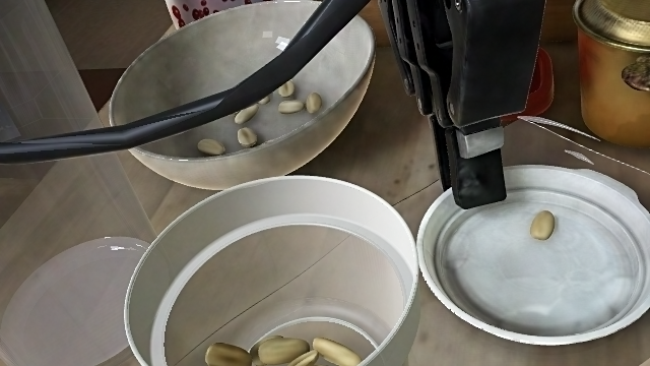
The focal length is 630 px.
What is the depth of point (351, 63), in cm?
36.6
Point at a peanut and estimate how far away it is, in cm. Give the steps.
Location: (207, 145)
Edge pixels: (198, 146), (224, 146)
Size in pixels = 224 - 198 = 26 px
True size ~ 1.5 cm
Depth = focal length * true size / size in pixels = 630 * 1.5 / 26 = 36.3 cm
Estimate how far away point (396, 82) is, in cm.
39.6
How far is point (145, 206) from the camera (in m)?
0.346
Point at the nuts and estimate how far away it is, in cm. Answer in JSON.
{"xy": [279, 348], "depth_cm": 24.5}
